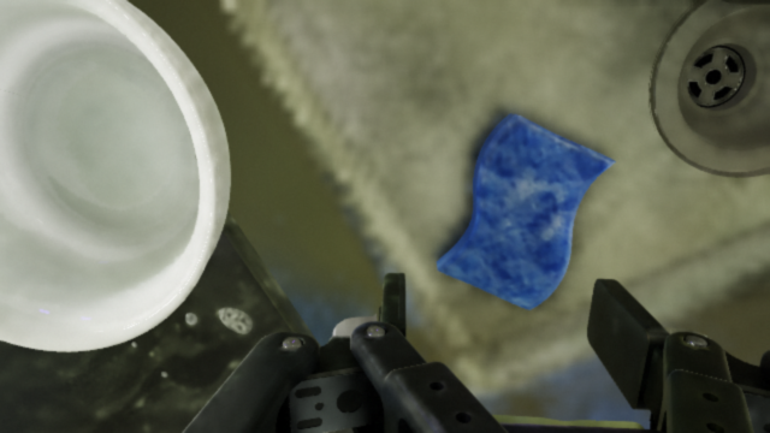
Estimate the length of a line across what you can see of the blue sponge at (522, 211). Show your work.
Real span ≈ 10.9 cm
Endpoints: (486, 292), (557, 134)
Apparent span = √((557 − 486)² + (292 − 134)²) = 173 px
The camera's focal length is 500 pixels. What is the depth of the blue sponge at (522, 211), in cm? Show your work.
Distance = focal length × real span ÷ apparent span = 500 × 10.9 ÷ 173 = 31.5 cm
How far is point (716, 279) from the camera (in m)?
0.321
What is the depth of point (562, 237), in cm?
31.8
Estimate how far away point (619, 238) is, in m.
0.333
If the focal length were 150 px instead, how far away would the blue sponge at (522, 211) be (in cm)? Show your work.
Distance = focal length × real span ÷ apparent span = 150 × 10.9 ÷ 173 = 9.5 cm
